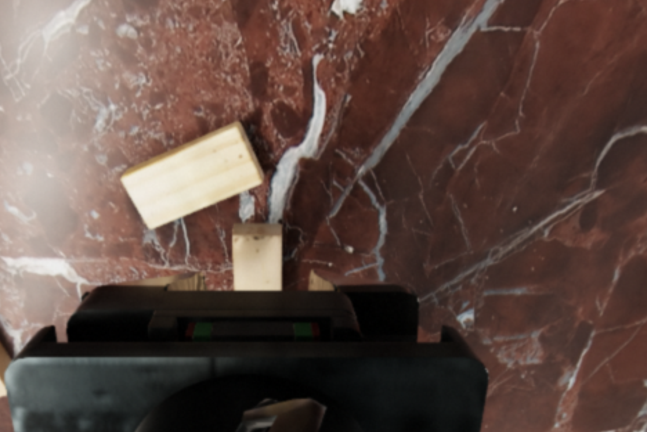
Operator: how much the gripper must go left-right, up-down and front-back for touching the light wood block at pixel [158, 201] in centimetres?
Robot: Left by 4.6 centimetres, up by 3.1 centimetres, forward by 2.6 centimetres
Operator: I need to line up with point [635, 369]. How far sideways in centimetres?
Robot: Right by 21.8 centimetres
Operator: Is point [502, 182] to the gripper's left or to its right?
Robot: Right
